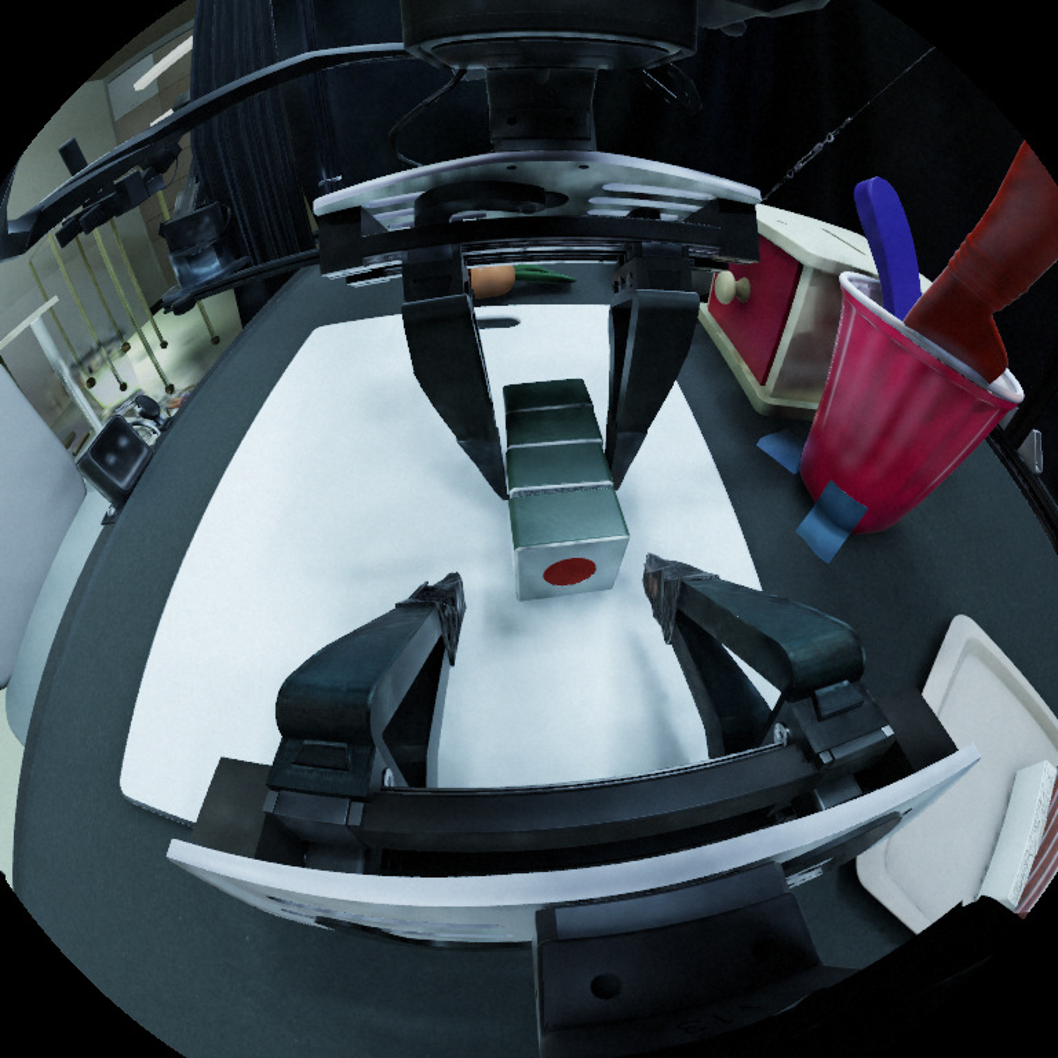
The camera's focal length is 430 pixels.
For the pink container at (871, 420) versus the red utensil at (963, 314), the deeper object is the pink container.
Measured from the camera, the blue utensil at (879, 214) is 11.4 centimeters away.
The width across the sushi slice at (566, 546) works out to 3.8 centimeters.
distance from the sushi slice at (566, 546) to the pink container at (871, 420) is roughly 13.6 centimeters
